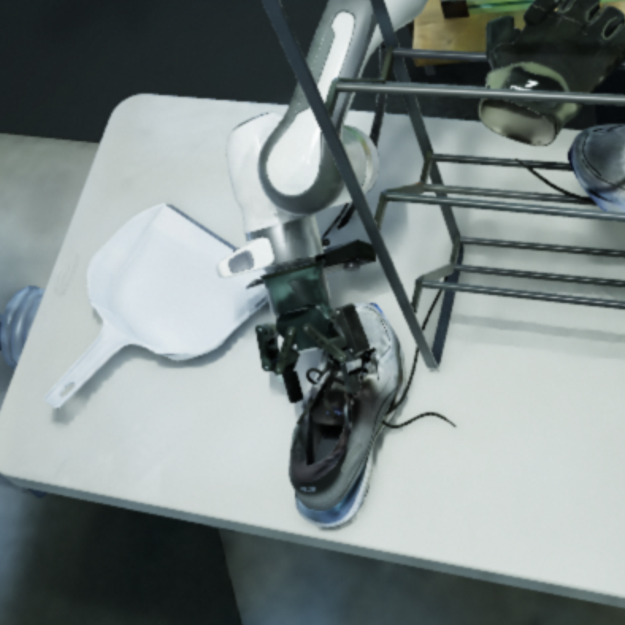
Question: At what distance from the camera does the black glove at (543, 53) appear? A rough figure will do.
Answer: approximately 4 ft

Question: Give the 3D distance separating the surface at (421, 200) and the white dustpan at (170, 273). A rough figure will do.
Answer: approximately 2 ft

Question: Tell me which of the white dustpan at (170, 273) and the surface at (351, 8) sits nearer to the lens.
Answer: the surface at (351, 8)

